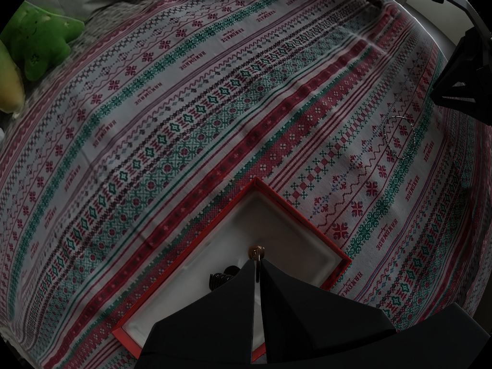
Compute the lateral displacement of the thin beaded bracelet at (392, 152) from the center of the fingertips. 17.4 centimeters right
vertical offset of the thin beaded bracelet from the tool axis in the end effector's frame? 6.5 centimeters up
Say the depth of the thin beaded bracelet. about 19.5 centimeters
